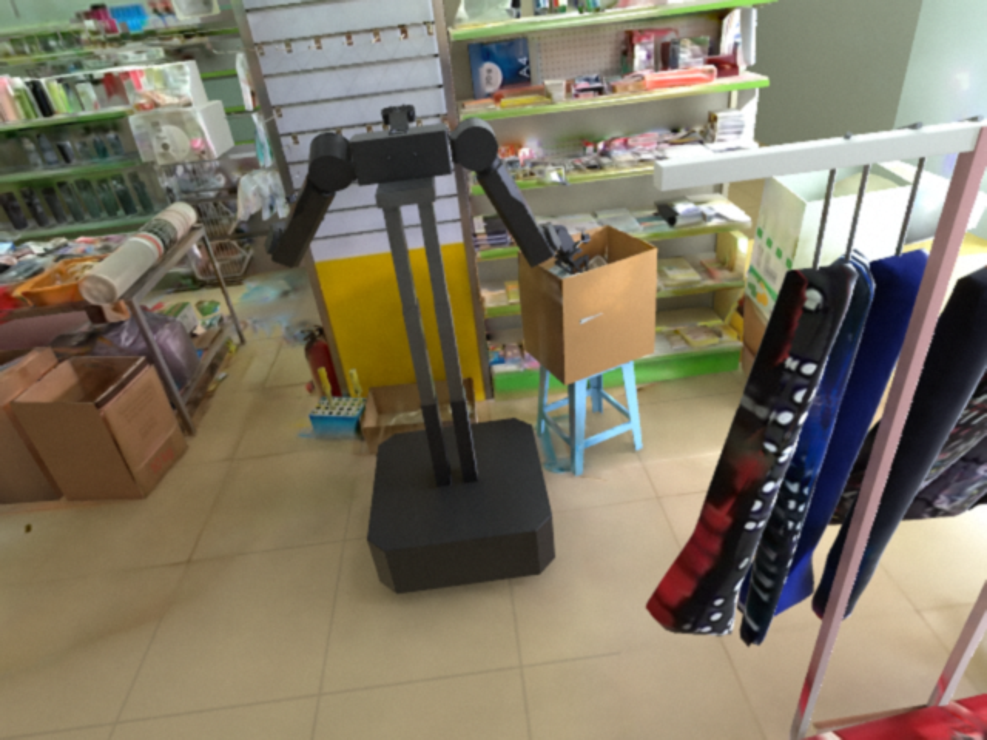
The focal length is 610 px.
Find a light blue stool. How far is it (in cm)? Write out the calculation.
Position in the image: (596, 392)
Opposite edges: (536, 420), (638, 417)
Size in the image = √((638 - 536)² + (420 - 417)²) = 102 px
Actual size ≈ 43.3 cm
Distance from the camera = focal length · actual size / size in the image = 610 · 43.3 / 102 = 259.0 cm
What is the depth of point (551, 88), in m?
2.356
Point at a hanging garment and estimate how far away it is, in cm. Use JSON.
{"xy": [796, 352], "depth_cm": 88.7}
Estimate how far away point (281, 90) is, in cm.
223.5
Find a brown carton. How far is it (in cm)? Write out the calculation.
Position in the image: (124, 426)
Opposite edges: (66, 359), (148, 494)
Size in the image = √((148 - 66)² + (494 - 359)²) = 158 px
Actual size ≈ 71.1 cm
Distance from the camera = focal length · actual size / size in the image = 610 · 71.1 / 158 = 274.5 cm
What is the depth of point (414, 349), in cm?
186.5
